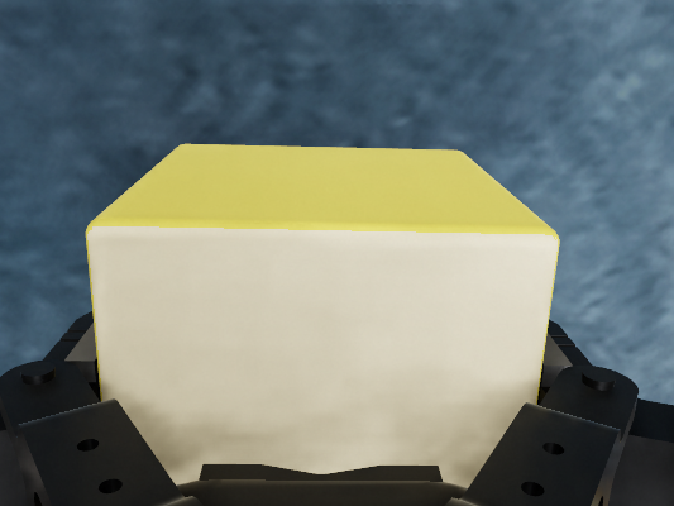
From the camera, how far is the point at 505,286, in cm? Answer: 10 centimetres
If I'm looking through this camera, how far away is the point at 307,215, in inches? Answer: 4 inches
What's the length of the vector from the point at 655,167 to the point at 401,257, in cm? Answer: 14 centimetres
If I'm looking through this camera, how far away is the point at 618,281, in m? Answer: 0.22 metres
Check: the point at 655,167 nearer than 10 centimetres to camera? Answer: no
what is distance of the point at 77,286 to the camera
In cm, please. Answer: 21 centimetres
